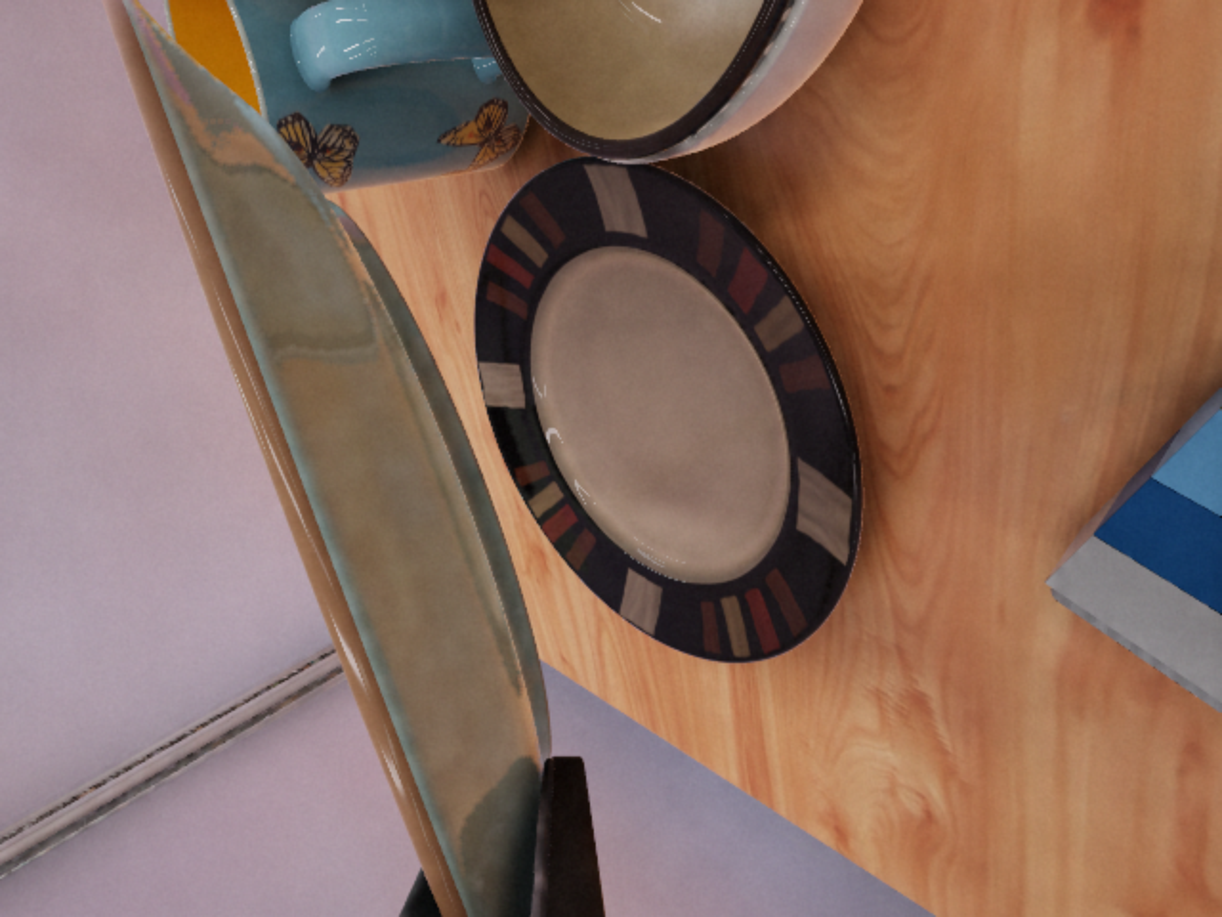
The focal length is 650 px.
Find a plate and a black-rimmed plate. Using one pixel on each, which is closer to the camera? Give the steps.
Plate: at (377, 461), depth ≈ 6.6 cm
Black-rimmed plate: at (640, 354), depth ≈ 28.2 cm
Compare the depths: 6.6 < 28.2
Closer: plate
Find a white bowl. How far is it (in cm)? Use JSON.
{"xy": [806, 39], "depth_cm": 13.3}
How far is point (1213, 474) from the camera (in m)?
0.132
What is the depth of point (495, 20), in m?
0.182
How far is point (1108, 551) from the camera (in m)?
0.152
